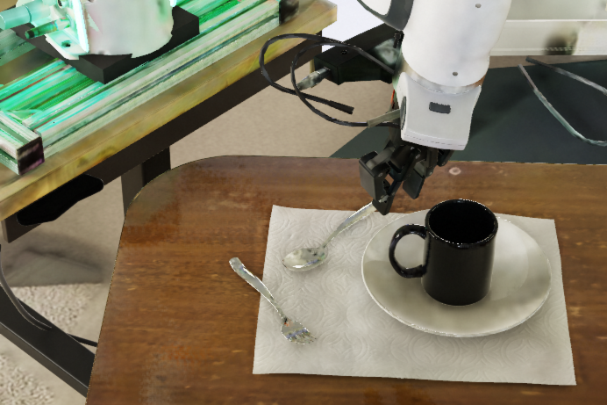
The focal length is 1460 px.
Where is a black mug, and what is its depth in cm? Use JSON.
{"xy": [455, 234], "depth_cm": 170.2}
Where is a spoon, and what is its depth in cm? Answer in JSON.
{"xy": [310, 260], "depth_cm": 173.9}
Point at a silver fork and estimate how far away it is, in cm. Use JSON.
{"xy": [296, 329], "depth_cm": 164.9}
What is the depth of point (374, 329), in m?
1.65
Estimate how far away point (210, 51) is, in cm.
199.4
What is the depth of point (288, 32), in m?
2.06
